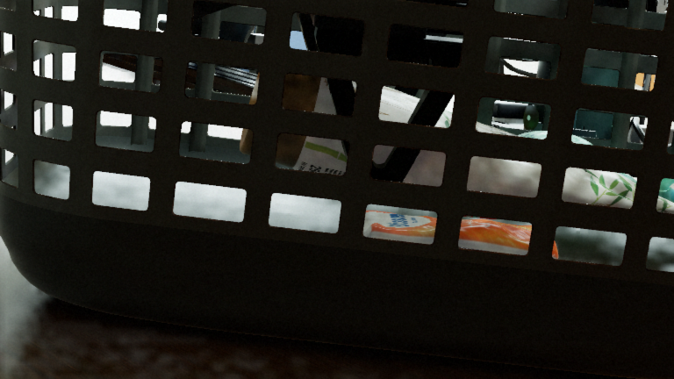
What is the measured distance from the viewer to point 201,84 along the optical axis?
0.85 metres

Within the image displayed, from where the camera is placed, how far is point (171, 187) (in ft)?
2.04

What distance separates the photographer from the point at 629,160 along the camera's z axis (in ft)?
2.03

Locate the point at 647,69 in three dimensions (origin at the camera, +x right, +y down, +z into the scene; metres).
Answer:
(0.160, -0.062, 0.856)

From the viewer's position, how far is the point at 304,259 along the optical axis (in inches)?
24.74

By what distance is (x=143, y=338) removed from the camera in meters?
0.63

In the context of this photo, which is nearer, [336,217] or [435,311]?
[435,311]

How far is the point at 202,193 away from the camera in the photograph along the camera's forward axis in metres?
0.80

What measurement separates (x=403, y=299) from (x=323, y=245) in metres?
0.04

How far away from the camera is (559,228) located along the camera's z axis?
2.719ft

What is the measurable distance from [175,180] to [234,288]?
47mm

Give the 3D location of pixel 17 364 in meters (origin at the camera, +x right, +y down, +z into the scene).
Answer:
(-0.110, 0.060, 0.573)

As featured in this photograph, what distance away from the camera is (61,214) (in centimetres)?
62.9

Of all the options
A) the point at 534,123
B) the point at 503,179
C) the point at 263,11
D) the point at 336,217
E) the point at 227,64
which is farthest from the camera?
the point at 534,123

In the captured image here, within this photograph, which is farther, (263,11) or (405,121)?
(263,11)

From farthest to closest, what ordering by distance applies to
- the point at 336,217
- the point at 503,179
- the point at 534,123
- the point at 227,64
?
the point at 534,123 → the point at 336,217 → the point at 503,179 → the point at 227,64

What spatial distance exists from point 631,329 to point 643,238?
0.04 m

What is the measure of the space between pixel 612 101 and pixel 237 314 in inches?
6.40

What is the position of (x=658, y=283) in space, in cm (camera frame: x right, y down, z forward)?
(12.2, 3.6, 63.2)

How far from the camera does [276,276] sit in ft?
2.07

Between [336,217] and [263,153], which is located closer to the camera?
[263,153]

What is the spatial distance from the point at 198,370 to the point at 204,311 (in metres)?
0.04

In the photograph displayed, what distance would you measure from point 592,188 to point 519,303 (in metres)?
0.10
